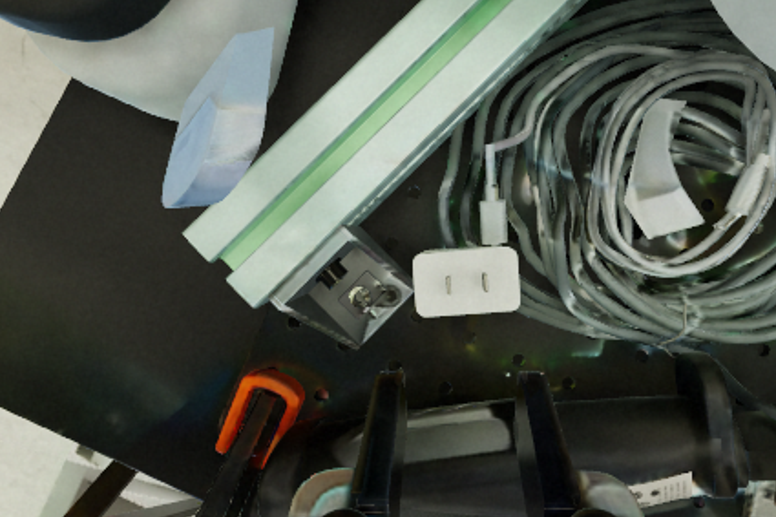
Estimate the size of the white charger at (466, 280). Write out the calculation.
Actual span ≈ 3.7 cm
Opposite edges: (414, 284), (518, 277)
Apparent span = √((518 − 414)² + (284 − 277)²) = 104 px
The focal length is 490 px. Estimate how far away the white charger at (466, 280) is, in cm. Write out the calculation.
Distance = focal length × actual span / apparent span = 490 × 3.7 / 104 = 17.4 cm
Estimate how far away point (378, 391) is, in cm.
11.7
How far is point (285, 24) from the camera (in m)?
0.209
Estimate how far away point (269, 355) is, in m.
0.224
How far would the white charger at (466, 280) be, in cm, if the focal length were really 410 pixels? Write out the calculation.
Distance = focal length × actual span / apparent span = 410 × 3.7 / 104 = 14.6 cm
